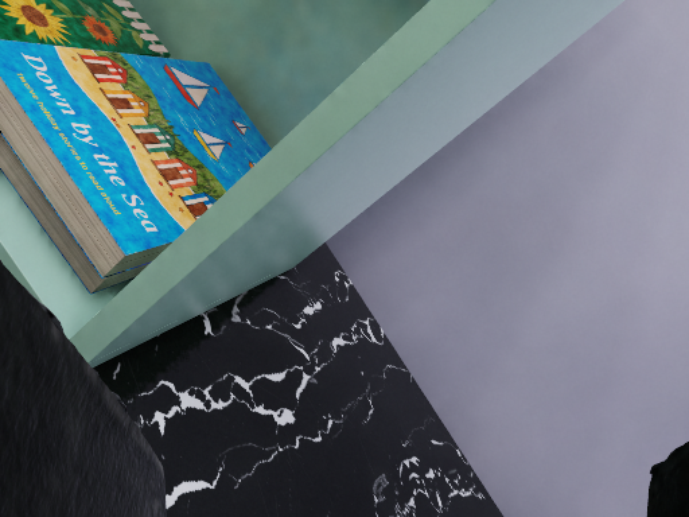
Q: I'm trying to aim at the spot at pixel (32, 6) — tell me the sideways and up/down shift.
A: 0.199m to the left; 0.135m up
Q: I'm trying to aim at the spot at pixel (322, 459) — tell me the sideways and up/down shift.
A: 0.022m to the left; 0.148m down
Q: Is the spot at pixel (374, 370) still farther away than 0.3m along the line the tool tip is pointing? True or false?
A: true
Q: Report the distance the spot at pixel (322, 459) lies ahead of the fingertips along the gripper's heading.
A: 0.312m
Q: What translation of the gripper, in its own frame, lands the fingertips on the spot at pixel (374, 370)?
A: 0.016m to the right; 0.127m down; 0.428m forward
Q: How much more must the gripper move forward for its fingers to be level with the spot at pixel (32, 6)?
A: 0.336m
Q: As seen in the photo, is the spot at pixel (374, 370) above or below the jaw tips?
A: above
